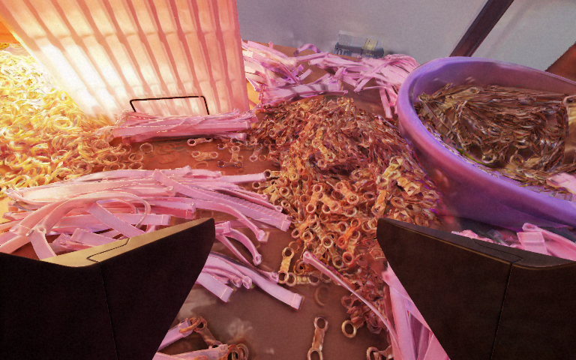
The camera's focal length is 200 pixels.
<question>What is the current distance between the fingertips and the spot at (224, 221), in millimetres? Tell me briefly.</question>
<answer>289 mm.</answer>
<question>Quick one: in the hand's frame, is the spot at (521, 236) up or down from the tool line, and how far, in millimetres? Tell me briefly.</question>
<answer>Move the gripper 65 mm down.</answer>
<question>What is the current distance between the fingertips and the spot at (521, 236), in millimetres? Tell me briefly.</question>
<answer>298 mm.</answer>
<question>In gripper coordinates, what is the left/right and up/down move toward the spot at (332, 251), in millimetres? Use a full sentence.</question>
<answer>It's 73 mm right and 144 mm down in the gripper's frame.</answer>
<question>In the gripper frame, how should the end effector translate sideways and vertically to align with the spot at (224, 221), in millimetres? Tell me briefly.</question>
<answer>Shift 115 mm left and 97 mm down.</answer>
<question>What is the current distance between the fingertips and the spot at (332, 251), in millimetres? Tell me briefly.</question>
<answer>281 mm.</answer>
